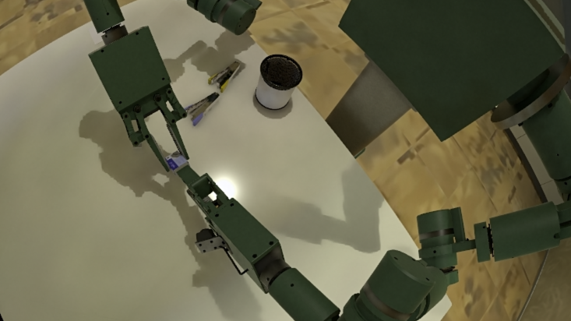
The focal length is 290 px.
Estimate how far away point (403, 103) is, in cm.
50.6
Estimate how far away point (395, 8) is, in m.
0.381
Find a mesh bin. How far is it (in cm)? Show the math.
Location: (281, 82)
Edge pixels: (263, 107), (288, 56)
Size in pixels = sqrt((288 - 263)^2 + (107 - 56)^2) = 57 px
Physical size: about 12.9 cm
Distance from the camera = focal length * physical size / size in pixels = 290 * 12.9 / 57 = 65.6 cm
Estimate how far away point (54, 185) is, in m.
0.531
